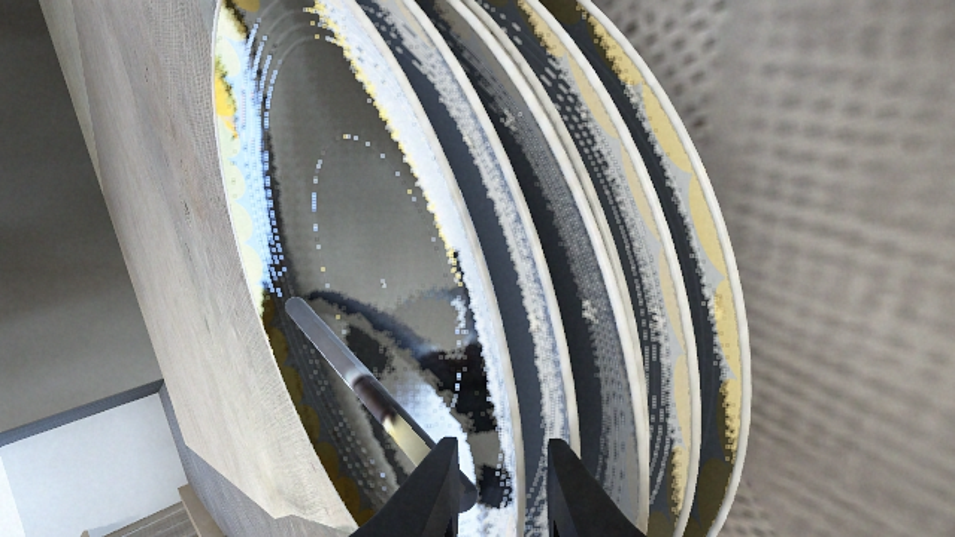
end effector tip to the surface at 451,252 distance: 0.054 meters
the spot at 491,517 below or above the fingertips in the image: below
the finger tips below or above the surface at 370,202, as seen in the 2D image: below
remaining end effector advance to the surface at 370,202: 0.088 meters
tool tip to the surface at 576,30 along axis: 0.048 meters
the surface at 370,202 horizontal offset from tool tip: left 0.045 meters
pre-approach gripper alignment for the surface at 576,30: right 0.015 meters / up 0.080 meters
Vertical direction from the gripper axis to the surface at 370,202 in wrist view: up
